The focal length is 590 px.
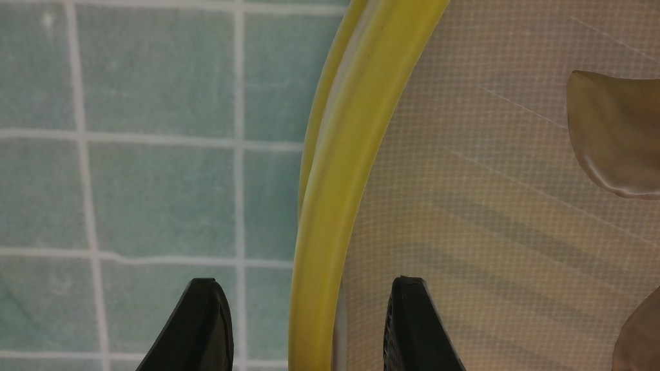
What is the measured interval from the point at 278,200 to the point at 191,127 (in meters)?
0.034

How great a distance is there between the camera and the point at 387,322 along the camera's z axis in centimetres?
10.6

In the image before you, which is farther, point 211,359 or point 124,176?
point 124,176

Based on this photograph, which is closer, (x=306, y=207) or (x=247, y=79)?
(x=306, y=207)

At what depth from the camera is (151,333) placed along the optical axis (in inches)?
7.89

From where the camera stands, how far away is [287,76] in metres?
0.171

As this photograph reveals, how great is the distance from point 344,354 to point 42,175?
115 millimetres

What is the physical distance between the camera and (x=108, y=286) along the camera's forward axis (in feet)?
0.636

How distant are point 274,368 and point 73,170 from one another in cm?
9.3

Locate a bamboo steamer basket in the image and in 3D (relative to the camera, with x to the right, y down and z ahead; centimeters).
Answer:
[339,168], at (0.1, -0.2, 7.9)

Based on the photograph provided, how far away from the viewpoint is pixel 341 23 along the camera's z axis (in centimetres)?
13.1

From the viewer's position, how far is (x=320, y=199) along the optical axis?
8.2cm

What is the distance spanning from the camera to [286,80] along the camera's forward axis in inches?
6.74

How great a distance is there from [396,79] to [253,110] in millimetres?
107

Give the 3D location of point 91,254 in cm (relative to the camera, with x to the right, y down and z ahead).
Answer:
(-7.7, 2.2, 19.0)

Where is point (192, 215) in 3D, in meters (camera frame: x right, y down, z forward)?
(-0.043, 0.009, 0.184)

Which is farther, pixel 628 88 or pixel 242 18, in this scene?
pixel 242 18

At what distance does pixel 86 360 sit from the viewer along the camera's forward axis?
20.4cm
